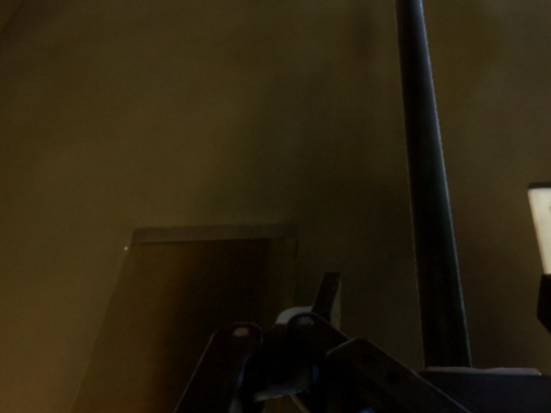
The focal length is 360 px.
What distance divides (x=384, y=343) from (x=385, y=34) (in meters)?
0.421

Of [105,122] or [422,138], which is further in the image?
[105,122]

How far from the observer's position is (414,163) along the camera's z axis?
0.183 meters

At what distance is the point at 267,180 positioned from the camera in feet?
1.456

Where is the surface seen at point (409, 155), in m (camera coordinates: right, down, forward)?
(0.079, -0.029, 0.188)

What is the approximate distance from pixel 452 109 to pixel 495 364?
11.21 inches

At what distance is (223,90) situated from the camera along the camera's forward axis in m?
0.551

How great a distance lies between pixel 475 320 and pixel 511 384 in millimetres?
251

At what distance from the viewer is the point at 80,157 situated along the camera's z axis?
1.917 feet

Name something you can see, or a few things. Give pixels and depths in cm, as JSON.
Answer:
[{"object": "black floor lamp", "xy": [436, 319], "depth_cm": 14.3}]

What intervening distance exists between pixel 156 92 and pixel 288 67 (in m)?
0.208

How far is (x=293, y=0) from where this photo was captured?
599mm

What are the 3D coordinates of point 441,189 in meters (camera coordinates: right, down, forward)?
(0.089, -0.009, 0.170)

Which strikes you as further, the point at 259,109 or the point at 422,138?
the point at 259,109

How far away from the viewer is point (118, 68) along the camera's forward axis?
665mm

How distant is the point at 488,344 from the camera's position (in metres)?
0.272

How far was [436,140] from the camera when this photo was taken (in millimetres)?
185
